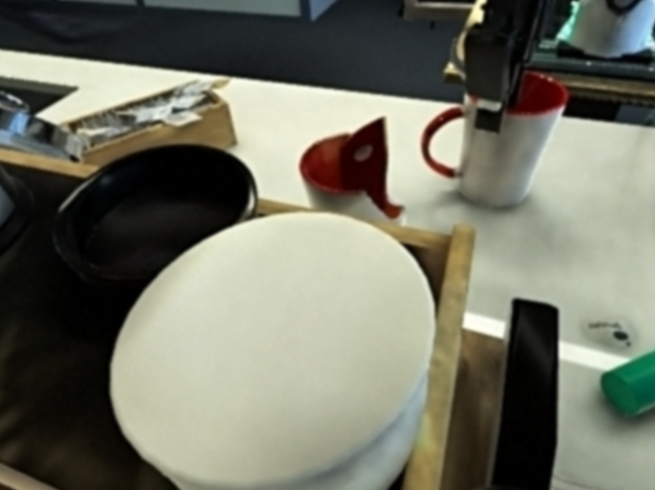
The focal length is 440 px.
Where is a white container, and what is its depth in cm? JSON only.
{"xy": [250, 413], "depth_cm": 7.4}
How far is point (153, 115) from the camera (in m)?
0.506
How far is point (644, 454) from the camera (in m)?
0.279
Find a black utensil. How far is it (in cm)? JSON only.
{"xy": [531, 360], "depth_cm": 14.0}
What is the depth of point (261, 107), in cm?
64.8
